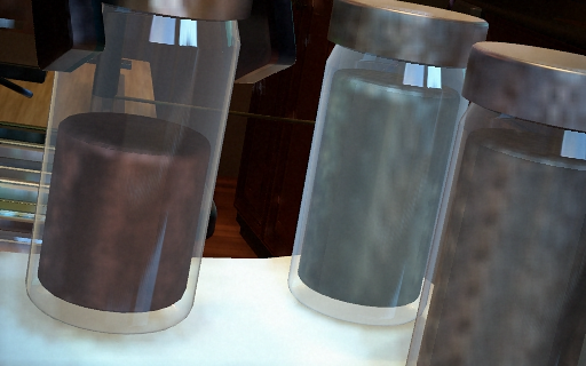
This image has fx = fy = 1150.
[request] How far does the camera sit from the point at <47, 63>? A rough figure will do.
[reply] 0.25 m
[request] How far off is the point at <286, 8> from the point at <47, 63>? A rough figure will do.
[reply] 0.06 m
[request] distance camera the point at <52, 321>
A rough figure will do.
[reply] 0.30 m
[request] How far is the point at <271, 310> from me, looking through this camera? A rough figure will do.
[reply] 0.33 m
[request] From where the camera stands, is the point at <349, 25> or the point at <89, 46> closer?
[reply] The point at <89, 46>
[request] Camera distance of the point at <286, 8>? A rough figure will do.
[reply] 0.27 m
